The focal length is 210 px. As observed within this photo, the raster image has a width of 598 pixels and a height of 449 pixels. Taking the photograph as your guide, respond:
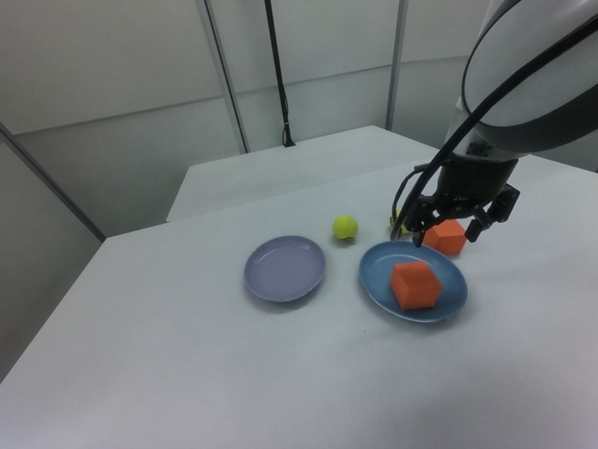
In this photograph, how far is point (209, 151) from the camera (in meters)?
1.23

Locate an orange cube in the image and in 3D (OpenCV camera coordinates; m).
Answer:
(416,292), at (0.207, 0.118, 0.363)

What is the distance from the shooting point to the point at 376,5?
1.07 m

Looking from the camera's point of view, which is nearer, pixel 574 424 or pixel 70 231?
pixel 574 424

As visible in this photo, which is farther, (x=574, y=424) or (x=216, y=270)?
(x=216, y=270)

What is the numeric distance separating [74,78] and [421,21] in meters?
1.67

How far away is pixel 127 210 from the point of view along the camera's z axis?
4.165ft

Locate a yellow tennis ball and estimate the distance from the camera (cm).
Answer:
(343, 224), 53.0 cm

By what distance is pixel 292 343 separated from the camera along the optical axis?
382 millimetres

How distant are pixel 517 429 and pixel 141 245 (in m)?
0.91

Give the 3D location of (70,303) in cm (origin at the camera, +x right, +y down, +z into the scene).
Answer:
(-58.3, 20.0, 52.6)

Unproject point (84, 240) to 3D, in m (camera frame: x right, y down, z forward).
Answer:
(-1.237, 0.093, 1.190)

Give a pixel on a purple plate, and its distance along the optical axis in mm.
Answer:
(288, 271), 504 mm

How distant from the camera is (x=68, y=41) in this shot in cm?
83.6

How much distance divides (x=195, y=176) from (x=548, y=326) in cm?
128.5

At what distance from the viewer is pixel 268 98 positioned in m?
1.17

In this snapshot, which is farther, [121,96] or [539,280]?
[121,96]

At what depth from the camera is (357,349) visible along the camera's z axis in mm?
361

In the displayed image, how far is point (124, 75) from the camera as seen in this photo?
93.7 centimetres

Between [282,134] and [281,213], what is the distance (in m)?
0.75
